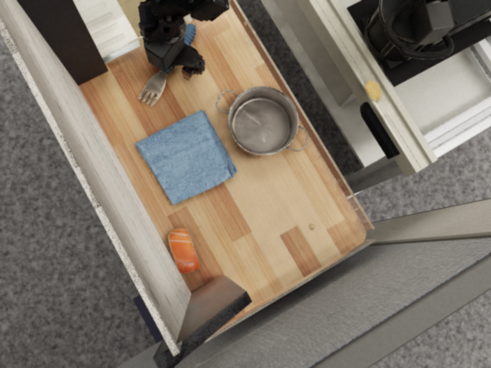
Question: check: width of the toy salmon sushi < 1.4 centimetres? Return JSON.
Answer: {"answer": false}

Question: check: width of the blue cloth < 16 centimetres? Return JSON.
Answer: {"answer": true}

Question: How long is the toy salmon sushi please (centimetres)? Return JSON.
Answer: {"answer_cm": 6.2}

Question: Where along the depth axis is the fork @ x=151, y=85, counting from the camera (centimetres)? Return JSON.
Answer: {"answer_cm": 69.7}

